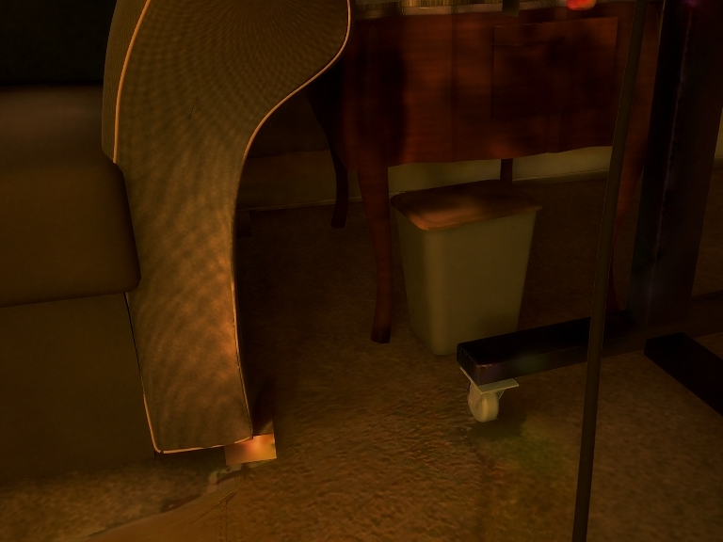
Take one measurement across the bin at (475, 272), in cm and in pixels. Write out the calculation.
Physical size ≈ 20.5 cm
Edges: (404, 282), (524, 283)
Apparent size = √((524 − 404)² + (283 − 282)²) = 120 px
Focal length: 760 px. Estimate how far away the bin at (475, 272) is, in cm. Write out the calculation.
Distance from the camera = focal length × physical size / apparent size = 760 × 20.5 / 120 = 129.8 cm
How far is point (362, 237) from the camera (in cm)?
179.3
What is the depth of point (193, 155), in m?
0.873
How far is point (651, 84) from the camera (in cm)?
120.5
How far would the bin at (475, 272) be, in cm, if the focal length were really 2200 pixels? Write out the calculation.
Distance from the camera = focal length × physical size / apparent size = 2200 × 20.5 / 120 = 375.8 cm
